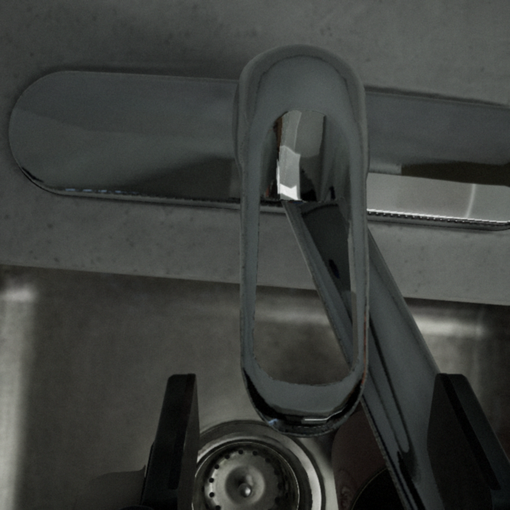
The tap at (303, 149) — how far ahead of the fingertips along the approach axis?
Answer:
Roughly 2.4 inches.
Operator here: in the gripper camera, should I jog up or down to aim at the tap at (303, 149)?
Answer:
Up.
How far to the side of the end effector does the spot at (84, 416) lie?
Answer:
Left by 5.4 inches.
